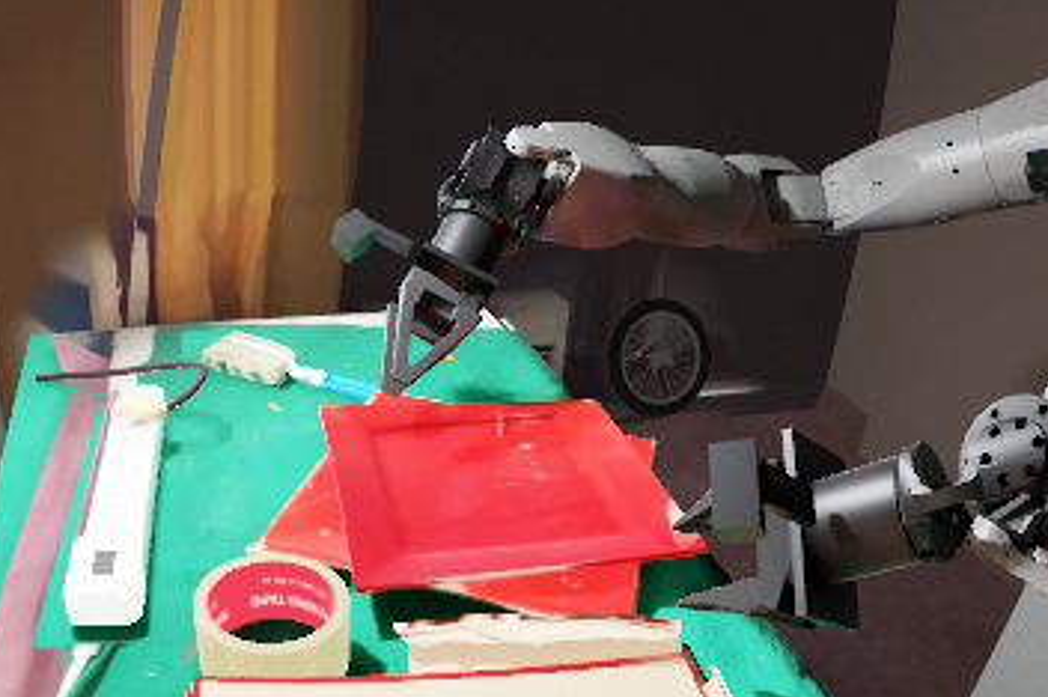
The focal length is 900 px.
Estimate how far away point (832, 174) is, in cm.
96.0
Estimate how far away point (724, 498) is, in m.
0.389
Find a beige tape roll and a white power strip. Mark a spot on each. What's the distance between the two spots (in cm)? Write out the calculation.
Beige tape roll: at (308, 603), depth ≈ 55.1 cm
White power strip: at (111, 576), depth ≈ 54.5 cm
Offset in the image plane ≈ 12.8 cm
Depth offset = 55.1 - 54.5 = 0.6 cm
Straight-line distance = √(offset in the image plane² + depth offset²) = √(12.8² + 0.6²) = 12.8 cm
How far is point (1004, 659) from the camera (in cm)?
79.6
